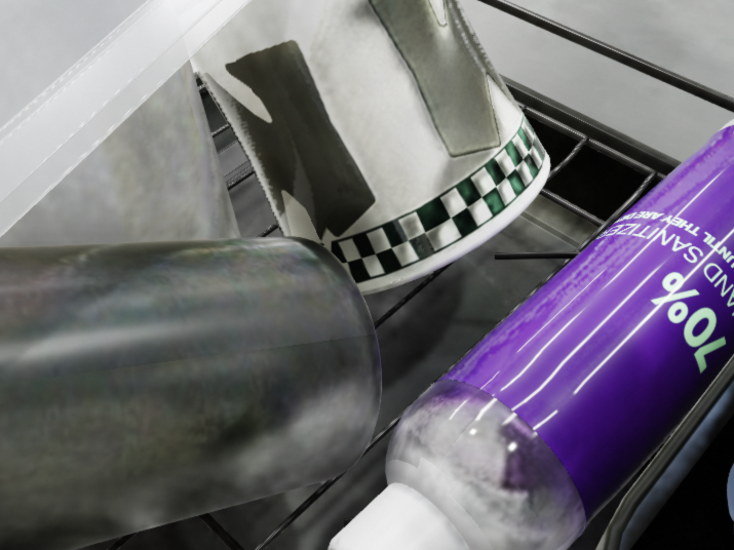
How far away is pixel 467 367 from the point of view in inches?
7.71

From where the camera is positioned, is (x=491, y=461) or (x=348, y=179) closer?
(x=491, y=461)

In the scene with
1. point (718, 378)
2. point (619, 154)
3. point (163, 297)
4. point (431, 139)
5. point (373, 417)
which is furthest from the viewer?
point (619, 154)

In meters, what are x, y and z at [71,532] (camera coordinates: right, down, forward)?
(-0.056, 0.048, 0.159)

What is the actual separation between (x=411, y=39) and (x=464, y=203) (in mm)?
44

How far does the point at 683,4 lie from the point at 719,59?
0.048 m

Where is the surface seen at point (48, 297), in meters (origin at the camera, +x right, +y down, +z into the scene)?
(-0.059, 0.004, 0.157)

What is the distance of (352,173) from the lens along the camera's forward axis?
220 millimetres

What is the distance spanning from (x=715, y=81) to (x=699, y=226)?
21.5 centimetres

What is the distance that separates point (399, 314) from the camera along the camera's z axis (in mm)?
299

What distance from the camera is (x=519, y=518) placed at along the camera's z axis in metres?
0.174

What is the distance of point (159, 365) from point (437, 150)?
96mm

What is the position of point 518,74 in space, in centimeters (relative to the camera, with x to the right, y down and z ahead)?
(7.3, -9.6, 40.9)

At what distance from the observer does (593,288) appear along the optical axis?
202 mm

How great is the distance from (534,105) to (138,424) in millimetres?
210

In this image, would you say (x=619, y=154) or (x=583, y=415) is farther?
(x=619, y=154)

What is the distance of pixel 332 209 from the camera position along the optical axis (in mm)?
227

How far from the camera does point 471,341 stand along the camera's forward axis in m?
0.289

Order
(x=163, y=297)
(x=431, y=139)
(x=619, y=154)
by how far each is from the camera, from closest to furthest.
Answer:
1. (x=163, y=297)
2. (x=431, y=139)
3. (x=619, y=154)

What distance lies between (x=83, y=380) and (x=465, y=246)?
0.109 m

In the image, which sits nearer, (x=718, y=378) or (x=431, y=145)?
(x=718, y=378)

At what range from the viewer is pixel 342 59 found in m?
0.210

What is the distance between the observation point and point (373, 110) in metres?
0.215
